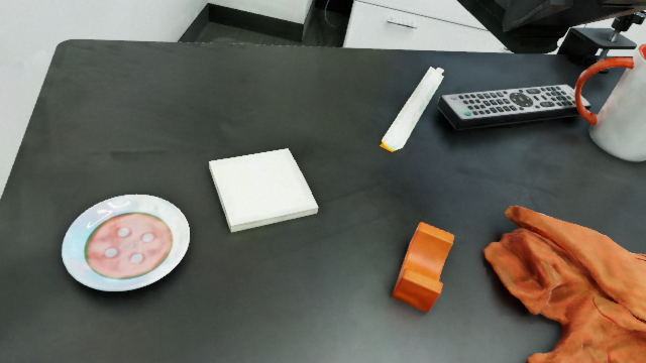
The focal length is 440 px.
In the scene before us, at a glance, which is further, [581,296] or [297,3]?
[297,3]

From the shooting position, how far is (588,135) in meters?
0.548

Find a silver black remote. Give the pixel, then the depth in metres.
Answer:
[562,103], 0.551 metres

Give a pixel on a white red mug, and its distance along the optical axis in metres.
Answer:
(618, 133), 0.509 metres

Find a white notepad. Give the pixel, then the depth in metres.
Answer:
(270,180), 0.397 metres

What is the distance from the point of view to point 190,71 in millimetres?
514

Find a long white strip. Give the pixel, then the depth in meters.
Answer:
(399, 136), 0.480 meters

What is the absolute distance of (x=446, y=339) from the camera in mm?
326

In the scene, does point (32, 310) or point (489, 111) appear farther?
point (489, 111)

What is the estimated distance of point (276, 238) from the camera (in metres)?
0.366

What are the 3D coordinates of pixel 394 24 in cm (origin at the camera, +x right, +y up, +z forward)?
(30.3, 66.8, 187.8)

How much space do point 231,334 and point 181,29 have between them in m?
1.855

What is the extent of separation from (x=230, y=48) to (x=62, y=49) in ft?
0.624

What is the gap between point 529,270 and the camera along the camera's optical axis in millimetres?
366

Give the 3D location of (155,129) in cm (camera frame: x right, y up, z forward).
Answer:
(-16.5, 5.1, 43.6)

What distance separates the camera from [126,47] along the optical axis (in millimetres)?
527

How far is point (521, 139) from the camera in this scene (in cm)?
52.0

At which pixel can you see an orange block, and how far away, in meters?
[421, 257], 0.358 meters

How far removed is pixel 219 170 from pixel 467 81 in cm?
37.3

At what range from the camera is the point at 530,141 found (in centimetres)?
52.0

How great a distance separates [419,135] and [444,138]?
0.030m

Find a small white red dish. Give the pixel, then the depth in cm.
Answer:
(110, 249), 33.0 cm

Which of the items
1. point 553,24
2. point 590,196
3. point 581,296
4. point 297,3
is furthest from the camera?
point 297,3
